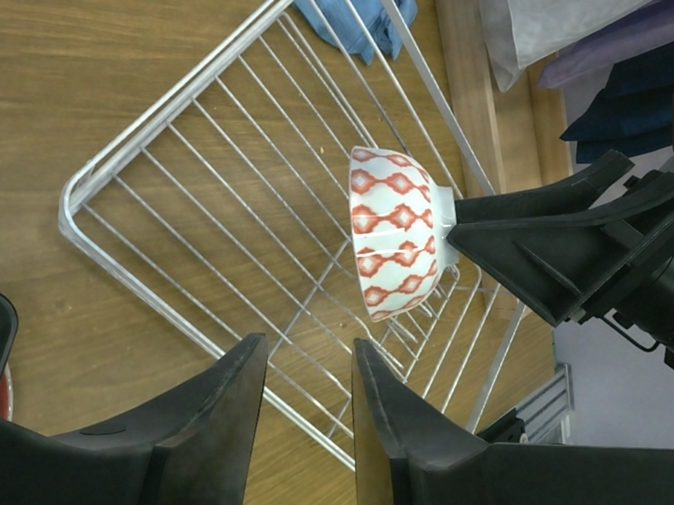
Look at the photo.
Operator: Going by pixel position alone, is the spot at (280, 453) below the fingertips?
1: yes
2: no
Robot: 1: yes
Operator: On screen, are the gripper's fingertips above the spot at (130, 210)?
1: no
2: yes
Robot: 1: no
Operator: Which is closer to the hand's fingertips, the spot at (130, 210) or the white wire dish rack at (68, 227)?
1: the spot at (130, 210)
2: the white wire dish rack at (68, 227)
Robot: 2: the white wire dish rack at (68, 227)
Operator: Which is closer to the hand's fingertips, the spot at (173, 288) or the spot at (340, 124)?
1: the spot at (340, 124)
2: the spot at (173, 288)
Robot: 2: the spot at (173, 288)
